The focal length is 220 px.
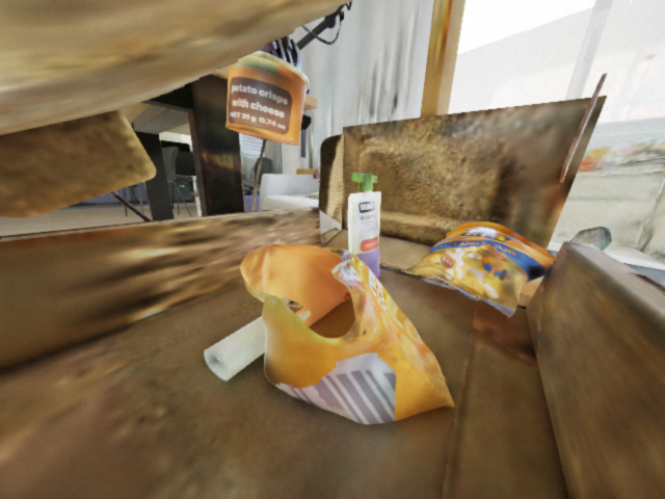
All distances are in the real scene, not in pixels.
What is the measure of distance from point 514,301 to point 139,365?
0.904 feet

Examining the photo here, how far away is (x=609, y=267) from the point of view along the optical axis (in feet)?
0.433

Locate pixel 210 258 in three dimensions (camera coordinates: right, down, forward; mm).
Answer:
(-126, 9, 223)

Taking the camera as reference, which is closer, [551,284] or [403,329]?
[403,329]

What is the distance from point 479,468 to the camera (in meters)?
0.096

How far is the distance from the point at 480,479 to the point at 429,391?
3.4cm

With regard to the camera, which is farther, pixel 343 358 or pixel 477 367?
pixel 477 367

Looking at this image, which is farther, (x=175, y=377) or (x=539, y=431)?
(x=175, y=377)

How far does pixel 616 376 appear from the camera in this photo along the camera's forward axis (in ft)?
0.294

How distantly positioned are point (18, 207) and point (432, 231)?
15.62 inches

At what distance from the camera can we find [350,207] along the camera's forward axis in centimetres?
23.8

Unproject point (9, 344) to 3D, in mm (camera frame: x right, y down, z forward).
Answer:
(-198, 58, 133)

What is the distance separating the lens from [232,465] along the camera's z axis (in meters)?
0.094

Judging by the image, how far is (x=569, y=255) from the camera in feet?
0.571

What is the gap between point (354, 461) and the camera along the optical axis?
98 millimetres

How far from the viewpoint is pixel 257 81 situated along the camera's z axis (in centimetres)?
19.4

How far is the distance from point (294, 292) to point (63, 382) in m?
0.142
